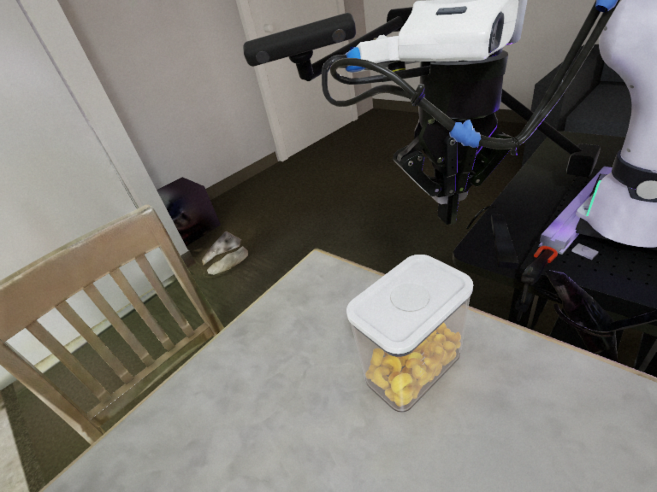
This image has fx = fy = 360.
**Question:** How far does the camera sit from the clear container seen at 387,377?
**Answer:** ~0.473 metres.

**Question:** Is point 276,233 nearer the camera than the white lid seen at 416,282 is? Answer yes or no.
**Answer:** No.

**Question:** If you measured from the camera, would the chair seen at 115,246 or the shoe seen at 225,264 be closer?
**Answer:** The chair.

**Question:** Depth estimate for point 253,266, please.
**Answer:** ~2.089 metres.

